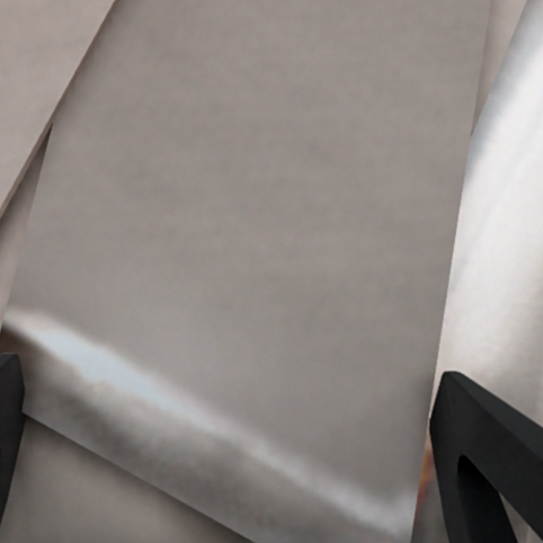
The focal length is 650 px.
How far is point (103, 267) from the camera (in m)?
0.13
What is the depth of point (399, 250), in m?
0.13
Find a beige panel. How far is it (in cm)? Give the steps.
Pixel: (274, 107)
Opposite edges: (48, 141), (460, 202)
Apparent size = √((460 − 48)² + (202 − 141)²) = 416 px
Real size ≈ 8.7 cm
Depth = focal length × real size / apparent size = 650 × 8.7 / 416 = 13.6 cm
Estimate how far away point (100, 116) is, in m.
0.14
